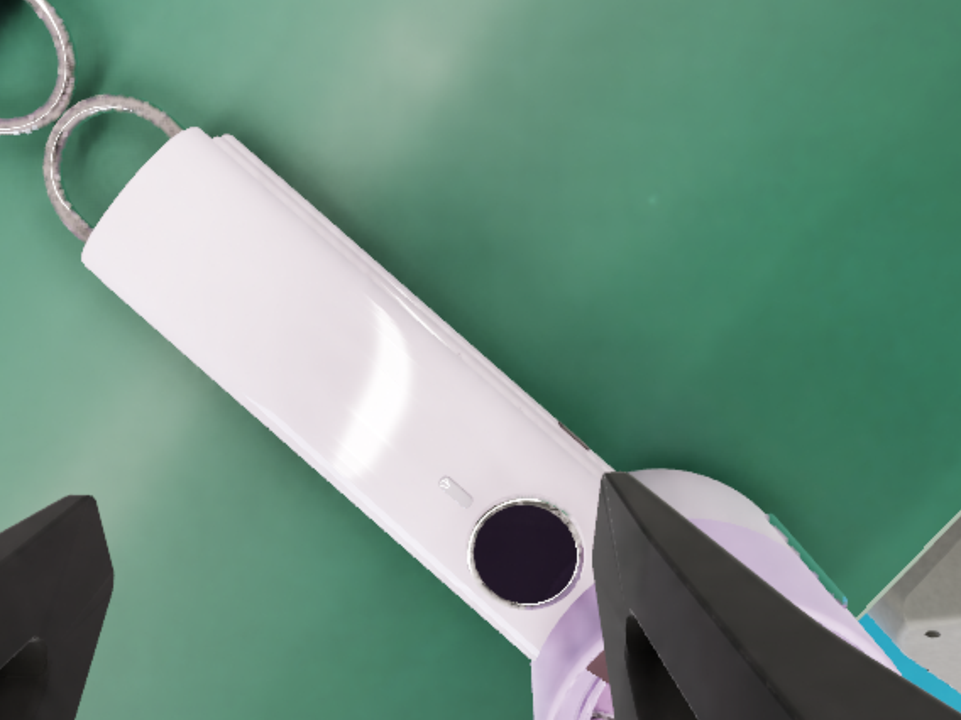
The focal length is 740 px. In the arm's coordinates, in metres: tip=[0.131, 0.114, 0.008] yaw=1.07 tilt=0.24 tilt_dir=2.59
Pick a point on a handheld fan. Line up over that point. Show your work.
Handheld fan: at (323, 352)
Where the gripper would land: (376, 378)
Offset right in the picture ≈ -0.010 m
Offset up in the picture ≈ 0.005 m
Picture right, in the arm's axes = (cos(yaw), sin(yaw)) = (cos(1.07), sin(1.07)) = (0.480, 0.877)
Picture up, in the arm's axes = (-sin(yaw), cos(yaw)) = (-0.877, 0.480)
Move = offset right · picture right + offset up · picture up = -0.010 · (0.480, 0.877) + 0.005 · (-0.877, 0.480) = (-0.009, -0.006) m
Goal = tip + move = (0.131, 0.114) + (-0.009, -0.006) = (0.122, 0.108) m
Distance to move = √((-0.009)² + (-0.006)²) = 0.011 m
Lined up to begin with (within 0.02 m)? 0.011 < 0.02, so yes
